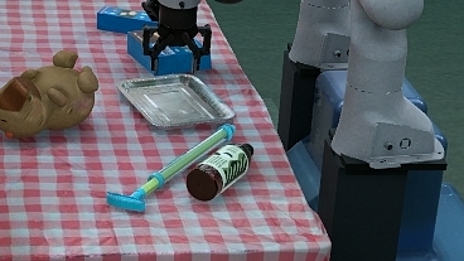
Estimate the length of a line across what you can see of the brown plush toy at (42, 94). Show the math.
Physical size ≈ 13.5 cm
Endpoints: (28, 69), (62, 129)
Apparent size = √((62 − 28)² + (129 − 69)²) = 69 px
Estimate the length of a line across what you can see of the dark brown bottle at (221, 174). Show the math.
Physical size ≈ 6.4 cm
Endpoints: (208, 157), (229, 185)
Apparent size = √((229 − 208)² + (185 − 157)²) = 35 px
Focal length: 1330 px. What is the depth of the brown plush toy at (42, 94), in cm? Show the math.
Depth = focal length × physical size / apparent size = 1330 × 13.5 / 69 = 260.2 cm
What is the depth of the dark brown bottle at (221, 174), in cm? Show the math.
Depth = focal length × physical size / apparent size = 1330 × 6.4 / 35 = 243.2 cm
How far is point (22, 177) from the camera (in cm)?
247.0
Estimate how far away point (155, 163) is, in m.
2.559
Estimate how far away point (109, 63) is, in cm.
300.6
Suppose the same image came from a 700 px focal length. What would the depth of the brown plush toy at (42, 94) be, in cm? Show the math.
Depth = focal length × physical size / apparent size = 700 × 13.5 / 69 = 137.0 cm
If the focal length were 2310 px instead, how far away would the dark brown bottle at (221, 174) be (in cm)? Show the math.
Depth = focal length × physical size / apparent size = 2310 × 6.4 / 35 = 422.4 cm
